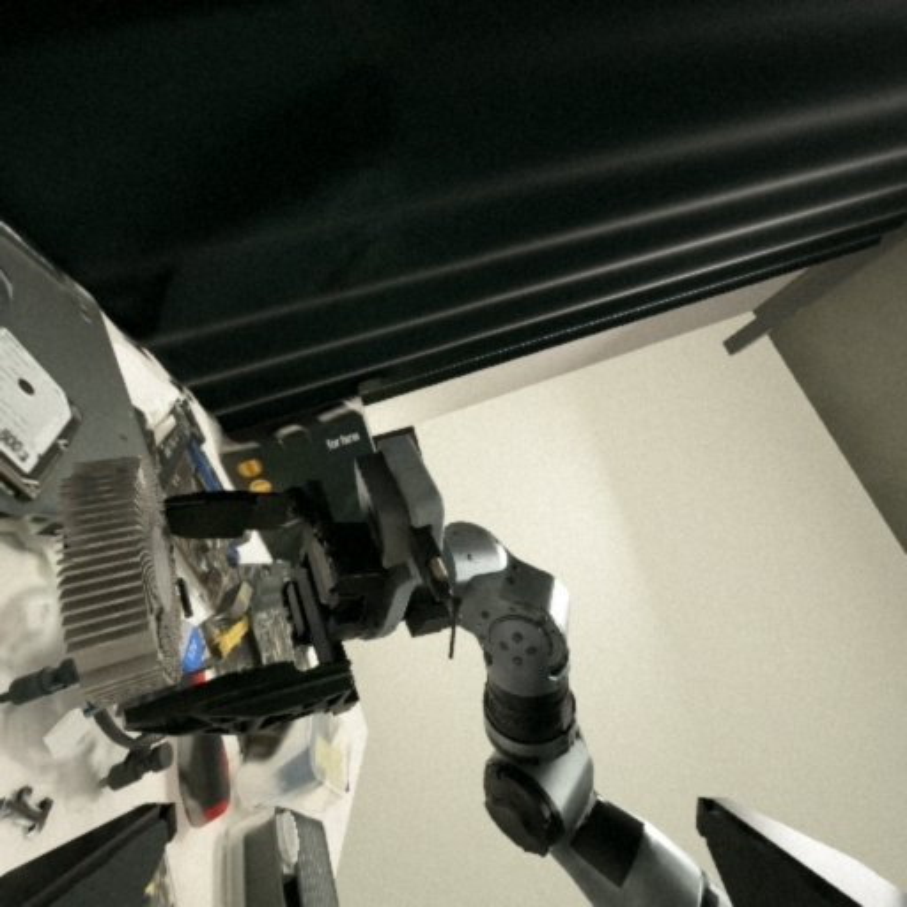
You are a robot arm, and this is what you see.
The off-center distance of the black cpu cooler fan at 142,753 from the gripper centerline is 18.3 cm left.
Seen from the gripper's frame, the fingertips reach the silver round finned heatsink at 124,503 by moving 10.3 cm left, 3.7 cm up and 6.9 cm forward.
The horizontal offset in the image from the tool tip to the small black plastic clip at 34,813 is 19.7 cm left.
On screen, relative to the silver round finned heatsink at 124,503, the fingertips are lower.
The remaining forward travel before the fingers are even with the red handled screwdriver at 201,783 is 22.5 cm.
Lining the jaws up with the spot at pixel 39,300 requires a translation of 29.3 cm left and 15.1 cm up.
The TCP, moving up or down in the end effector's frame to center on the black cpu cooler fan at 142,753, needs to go 13.2 cm down.
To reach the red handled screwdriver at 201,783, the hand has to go left.
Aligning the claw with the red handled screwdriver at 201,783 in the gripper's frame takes 18.0 cm left and 19.4 cm down.
